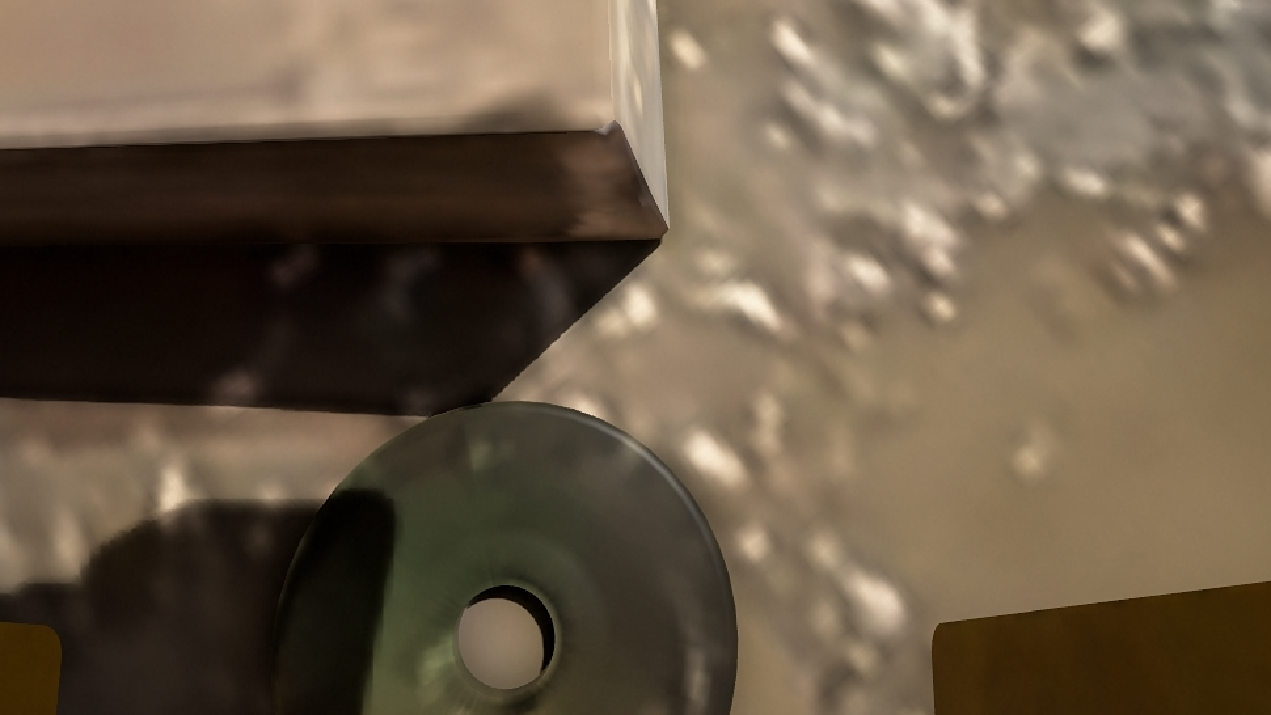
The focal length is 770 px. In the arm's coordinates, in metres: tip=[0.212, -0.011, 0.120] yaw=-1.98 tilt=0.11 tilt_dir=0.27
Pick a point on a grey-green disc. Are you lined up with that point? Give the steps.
Grey-green disc: at (395, 660)
Spot straight below the gripper: (556, 590)
Offset right in the picture ≈ -0.025 m
Offset up in the picture ≈ -0.011 m
Picture right, in the arm's axes = (cos(yaw), sin(yaw)) = (cos(-1.98), sin(-1.98)) = (-0.398, -0.917)
Picture up, in the arm's axes = (-sin(yaw), cos(yaw)) = (0.917, -0.398)
Move = offset right × picture right + offset up × picture up = -0.025 × (-0.398, -0.917) + (-0.011) × (0.917, -0.398) = (0.000, 0.027) m
Target = tip + move = (0.212, -0.011) + (0.000, 0.027) = (0.212, 0.016) m
Distance to move = √(0.000² + 0.027²) = 0.027 m
Lined up (within 0.02 m)? 0.027 ≥ 0.02, so no
